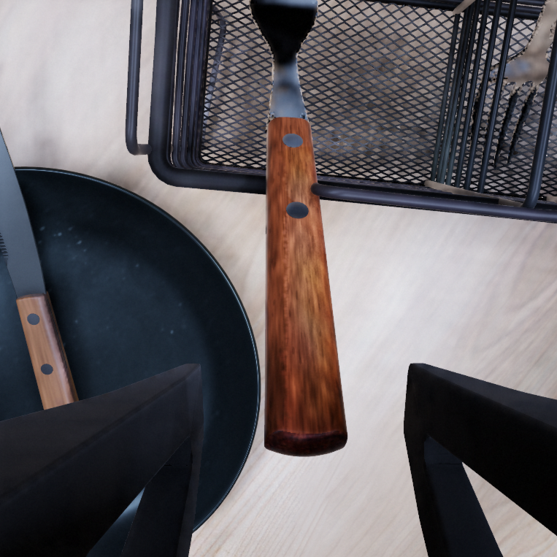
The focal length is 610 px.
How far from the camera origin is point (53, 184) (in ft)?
0.912

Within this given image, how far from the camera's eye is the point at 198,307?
0.304m

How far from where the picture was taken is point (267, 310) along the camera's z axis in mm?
138

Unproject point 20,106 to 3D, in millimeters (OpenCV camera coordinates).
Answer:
(-125, -83, 295)

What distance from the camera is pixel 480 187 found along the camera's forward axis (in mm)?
203

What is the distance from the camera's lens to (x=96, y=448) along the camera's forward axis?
0.053m

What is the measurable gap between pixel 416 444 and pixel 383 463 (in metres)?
0.249

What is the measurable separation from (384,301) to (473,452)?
0.801ft

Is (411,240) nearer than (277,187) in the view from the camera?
No

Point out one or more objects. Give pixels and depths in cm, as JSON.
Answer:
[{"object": "black wire utensil basket", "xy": [460, 201], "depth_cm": 15.4}, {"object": "fork", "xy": [315, 413], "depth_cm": 12.2}]

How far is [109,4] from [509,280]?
9.40 inches

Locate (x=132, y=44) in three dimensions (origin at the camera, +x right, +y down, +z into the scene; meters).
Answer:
(-0.035, -0.057, 0.148)

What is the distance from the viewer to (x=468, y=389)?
7.7 cm

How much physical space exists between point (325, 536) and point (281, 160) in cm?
25.5

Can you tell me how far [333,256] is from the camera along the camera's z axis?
0.311 meters

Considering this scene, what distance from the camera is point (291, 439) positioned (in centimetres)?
12.0

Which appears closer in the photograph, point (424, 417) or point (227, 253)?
point (424, 417)

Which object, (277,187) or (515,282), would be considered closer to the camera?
(277,187)
